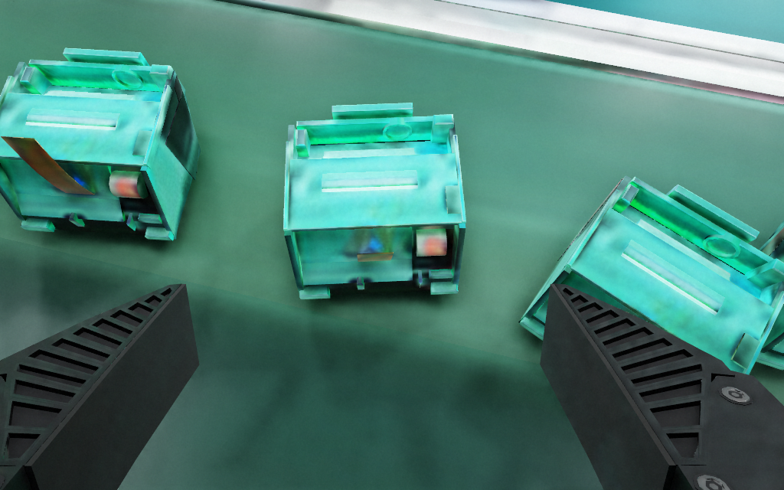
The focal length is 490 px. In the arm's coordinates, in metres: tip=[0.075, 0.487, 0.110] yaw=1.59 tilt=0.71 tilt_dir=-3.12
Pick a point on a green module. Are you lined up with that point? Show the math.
Green module: at (383, 230)
Spot straight below the gripper: (377, 323)
Gap right in the picture ≈ 0.003 m
Gap up in the picture ≈ 0.031 m
Picture right, in the arm's axes = (cos(yaw), sin(yaw)) = (cos(1.59), sin(1.59)) = (-0.019, 1.000)
Picture up, in the arm's axes = (-sin(yaw), cos(yaw)) = (-1.000, -0.019)
Move = gap right × picture right + gap up × picture up = 0.003 × (-0.019, 1.000) + 0.031 × (-1.000, -0.019) = (-0.031, 0.002) m
Target = tip + move = (0.075, 0.487) + (-0.031, 0.002) = (0.044, 0.489) m
Distance to move = √((-0.031)² + 0.002²) = 0.031 m
Lined up (within 0.02 m)? 0.031 ≥ 0.02, so no
